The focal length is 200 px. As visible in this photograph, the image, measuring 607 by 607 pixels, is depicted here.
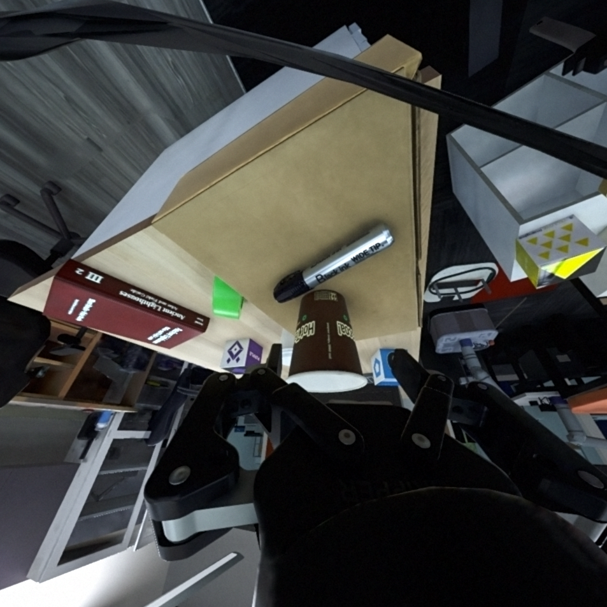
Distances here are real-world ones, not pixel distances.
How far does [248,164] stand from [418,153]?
11.4 centimetres

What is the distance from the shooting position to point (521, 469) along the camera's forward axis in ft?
0.208

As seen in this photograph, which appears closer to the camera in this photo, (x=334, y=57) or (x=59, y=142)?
(x=334, y=57)

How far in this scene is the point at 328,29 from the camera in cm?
70.4

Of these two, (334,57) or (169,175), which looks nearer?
(334,57)

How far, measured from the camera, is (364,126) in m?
0.127

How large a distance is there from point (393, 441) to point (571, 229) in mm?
816

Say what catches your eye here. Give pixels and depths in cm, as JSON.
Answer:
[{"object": "silver cylinder", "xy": [367, 248], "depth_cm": 17.5}, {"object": "dark red book", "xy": [131, 311], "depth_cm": 40.8}, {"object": "box", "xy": [553, 248], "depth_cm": 51.1}, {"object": "paper cup", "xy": [335, 346], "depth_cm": 20.2}]

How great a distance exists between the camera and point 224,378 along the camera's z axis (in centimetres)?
10.2

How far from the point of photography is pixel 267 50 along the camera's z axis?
0.257ft

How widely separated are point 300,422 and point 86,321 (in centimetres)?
59.4

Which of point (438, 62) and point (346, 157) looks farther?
point (438, 62)

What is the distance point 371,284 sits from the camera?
244 mm

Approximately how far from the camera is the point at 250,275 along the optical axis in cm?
23.8

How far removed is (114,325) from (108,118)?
3.301 ft

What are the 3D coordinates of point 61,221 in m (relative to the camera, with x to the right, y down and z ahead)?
(-1.325, -0.435, 1.207)

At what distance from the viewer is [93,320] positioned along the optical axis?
1.464 ft

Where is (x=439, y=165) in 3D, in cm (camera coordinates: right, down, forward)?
(65.5, -64.6, 98.9)
